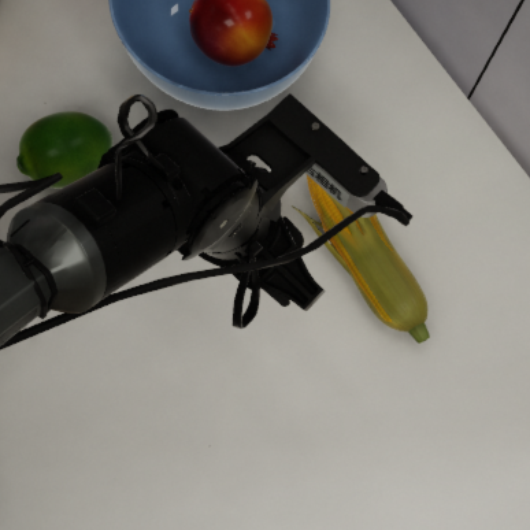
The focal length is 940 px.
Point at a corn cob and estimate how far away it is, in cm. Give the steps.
Location: (404, 310)
Edges: (364, 299), (407, 268)
Apparent size = sqrt((407 - 364)**2 + (299 - 268)**2) = 53 px
True size ~ 4.9 cm
Depth = focal length * true size / apparent size = 940 * 4.9 / 53 = 86.9 cm
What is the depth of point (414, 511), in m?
0.84
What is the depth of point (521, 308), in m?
0.91
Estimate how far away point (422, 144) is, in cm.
94.2
